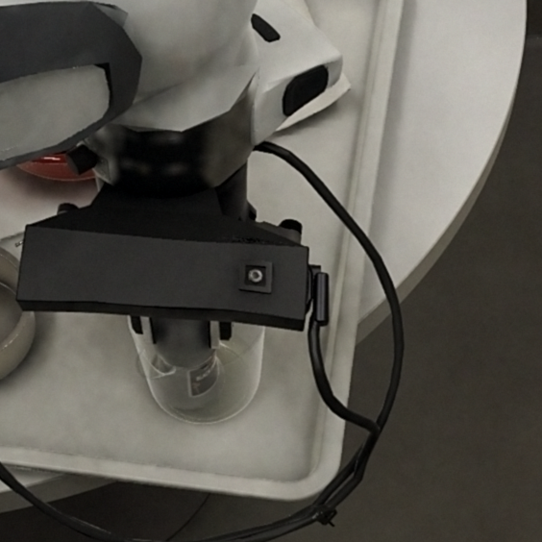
Query: If you stretched a string from the surface at 367,149 straight to the surface at 141,538, how long would it be? Reply in plain English.
Result: About 77.8 centimetres, straight-line.
Query: From this vantage point, how far off is the surface at 339,118? Reply in plain English.
Result: Close to 101.5 centimetres.
Query: Please report the distance between the lens and the surface at 141,538. Reply in plain English.
Result: Estimated at 160.7 centimetres.
Query: If I'm looking through this camera, how far away is the surface at 125,470? Reply in plain English.
Result: About 83.0 centimetres from the camera.
Query: Please tell me the depth of the surface at 367,149 as seen from the camera. Reply in plain English.
Result: Approximately 96.4 centimetres.
Query: Can you see whether the surface at 233,284 or the surface at 458,430 is farther from the camera? Reply in plain English.
Result: I think the surface at 458,430.
Query: How far away does the surface at 222,140 sit from the point where this was shot? Reply in plain English.
Result: Depth: 64.8 centimetres.
